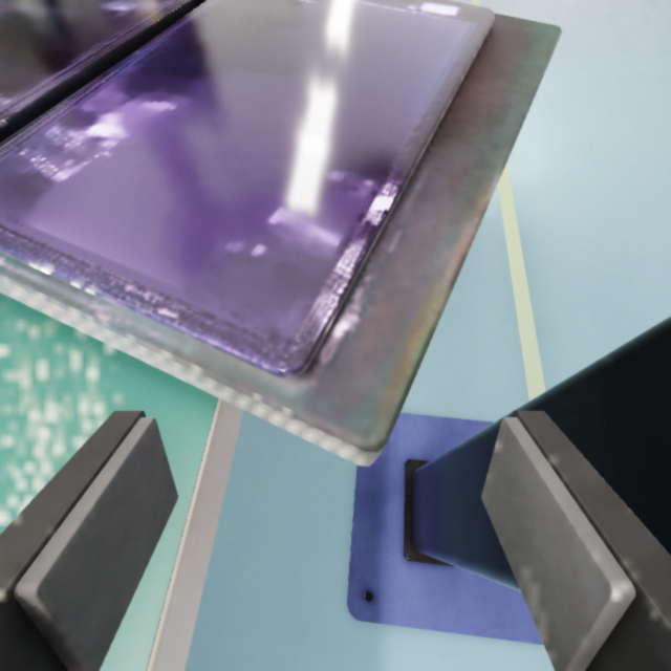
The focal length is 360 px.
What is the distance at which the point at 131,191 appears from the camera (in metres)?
0.136

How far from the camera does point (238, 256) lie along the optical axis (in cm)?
12.1

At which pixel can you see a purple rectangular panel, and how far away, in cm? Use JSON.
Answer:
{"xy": [199, 132], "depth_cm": 15.3}

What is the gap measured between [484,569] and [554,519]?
41.6cm

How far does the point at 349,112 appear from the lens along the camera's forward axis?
0.159 metres

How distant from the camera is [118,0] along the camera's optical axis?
0.700 ft

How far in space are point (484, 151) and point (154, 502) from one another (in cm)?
17.9

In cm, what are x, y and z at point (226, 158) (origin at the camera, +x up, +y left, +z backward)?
(7.2, 4.4, -14.5)

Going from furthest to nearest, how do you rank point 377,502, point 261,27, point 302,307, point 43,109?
1. point 377,502
2. point 261,27
3. point 43,109
4. point 302,307

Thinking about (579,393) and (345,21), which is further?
(579,393)

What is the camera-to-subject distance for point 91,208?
0.132m

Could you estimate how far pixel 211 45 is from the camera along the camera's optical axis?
7.38 inches

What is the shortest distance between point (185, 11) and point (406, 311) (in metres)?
0.237

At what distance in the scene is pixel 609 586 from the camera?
4.9cm

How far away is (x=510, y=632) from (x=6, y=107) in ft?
3.222

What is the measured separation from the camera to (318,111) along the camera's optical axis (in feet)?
0.524

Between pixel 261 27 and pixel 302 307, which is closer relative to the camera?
pixel 302 307

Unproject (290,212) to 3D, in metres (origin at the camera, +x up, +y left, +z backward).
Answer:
(0.045, 0.016, -0.131)
